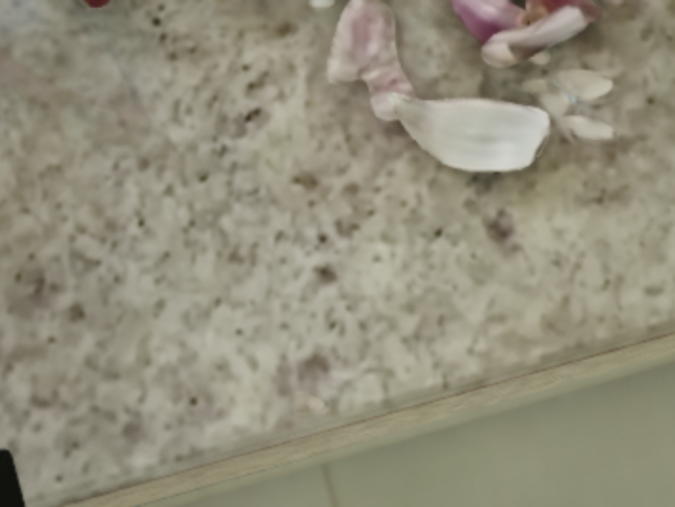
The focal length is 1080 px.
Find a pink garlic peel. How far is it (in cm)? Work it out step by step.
Pixel: (373, 44)
Endpoints: (327, 72), (396, 53)
Size in pixels = sqrt((396 - 327)**2 + (72 - 53)**2) = 72 px
Real size ~ 1.8 cm
Distance from the camera = focal length * real size / size in pixels = 1080 * 1.8 / 72 = 27.0 cm
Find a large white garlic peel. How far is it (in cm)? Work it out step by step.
Pixel: (501, 129)
Endpoints: (406, 129), (548, 139)
Size in pixels = sqrt((548 - 406)**2 + (139 - 129)**2) = 142 px
Real size ~ 3.5 cm
Distance from the camera = focal length * real size / size in pixels = 1080 * 3.5 / 142 = 26.6 cm
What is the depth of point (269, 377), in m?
0.257
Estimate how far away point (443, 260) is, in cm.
26.3
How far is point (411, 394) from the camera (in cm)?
25.7
